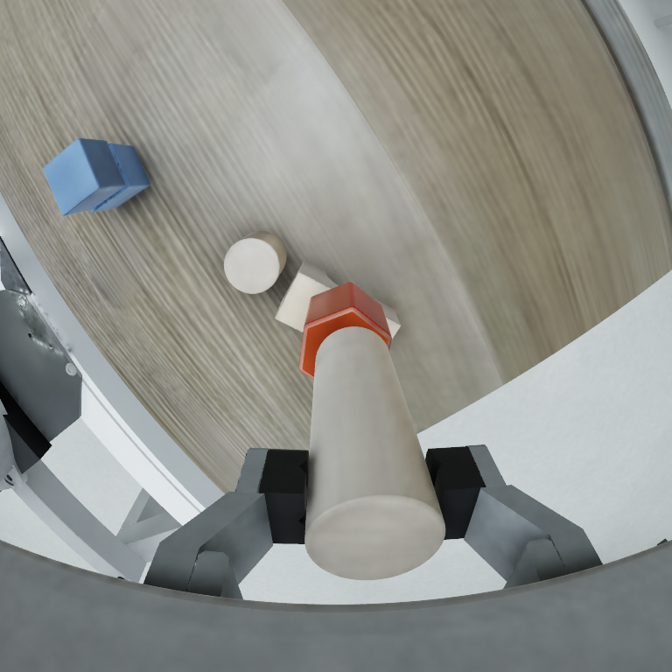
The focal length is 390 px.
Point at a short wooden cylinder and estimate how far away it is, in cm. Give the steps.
Location: (269, 257)
Edges: (236, 242), (275, 281)
Size in pixels = √((275 - 236)² + (281 - 242)²) = 55 px
Physical size ≈ 2.8 cm
Depth = focal length · physical size / size in pixels = 390 · 2.8 / 55 = 19.9 cm
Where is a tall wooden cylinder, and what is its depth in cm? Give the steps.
Location: (359, 420)
Edges: (309, 450), (424, 456)
Size in pixels = √((424 - 309)² + (456 - 450)²) = 115 px
Physical size ≈ 2.8 cm
Depth = focal length · physical size / size in pixels = 390 · 2.8 / 115 = 9.5 cm
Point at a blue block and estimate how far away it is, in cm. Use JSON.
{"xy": [73, 182], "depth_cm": 14.5}
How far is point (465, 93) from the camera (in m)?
0.18
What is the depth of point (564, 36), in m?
0.16
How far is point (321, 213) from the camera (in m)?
0.21
